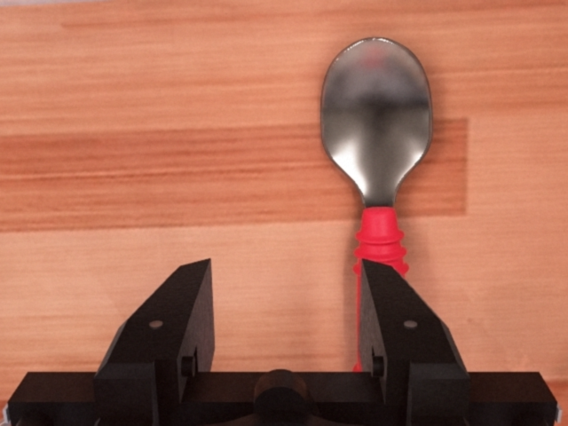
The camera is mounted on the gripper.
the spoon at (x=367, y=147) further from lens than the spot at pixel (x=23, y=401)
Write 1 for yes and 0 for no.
1
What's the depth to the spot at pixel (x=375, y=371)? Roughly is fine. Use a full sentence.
The scene depth at the spot at pixel (x=375, y=371) is 12 centimetres.
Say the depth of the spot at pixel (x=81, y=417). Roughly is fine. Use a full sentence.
Looking through the camera, the spot at pixel (x=81, y=417) is about 13 centimetres away.
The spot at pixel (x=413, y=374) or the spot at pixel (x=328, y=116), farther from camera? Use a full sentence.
Of the spot at pixel (x=413, y=374) and the spot at pixel (x=328, y=116), the one sitting further away is the spot at pixel (x=328, y=116).
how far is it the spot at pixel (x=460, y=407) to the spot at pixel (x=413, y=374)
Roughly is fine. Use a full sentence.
From the spot at pixel (x=460, y=407) to the spot at pixel (x=413, y=374) it is 1 centimetre.
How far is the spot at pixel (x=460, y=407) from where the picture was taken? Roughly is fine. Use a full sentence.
The spot at pixel (x=460, y=407) has a depth from the camera of 12 centimetres.
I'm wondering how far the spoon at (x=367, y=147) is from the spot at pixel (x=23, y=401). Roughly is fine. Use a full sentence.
The vector from the spot at pixel (x=23, y=401) to the spoon at (x=367, y=147) has a length of 13 centimetres.
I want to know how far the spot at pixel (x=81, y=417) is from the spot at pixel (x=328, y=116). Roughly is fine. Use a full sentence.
As the crow flies, the spot at pixel (x=81, y=417) to the spot at pixel (x=328, y=116) is 12 centimetres.
